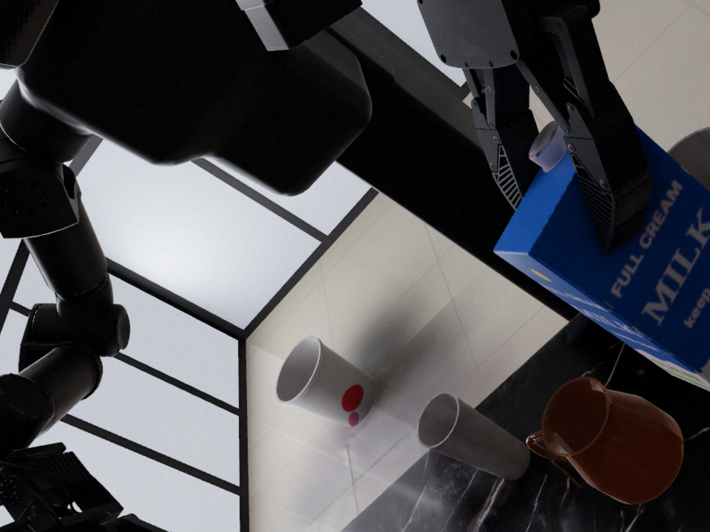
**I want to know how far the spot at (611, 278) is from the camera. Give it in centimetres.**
46.0 cm

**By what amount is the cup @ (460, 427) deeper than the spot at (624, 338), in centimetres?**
36.1 cm

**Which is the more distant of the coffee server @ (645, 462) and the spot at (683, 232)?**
the coffee server @ (645, 462)

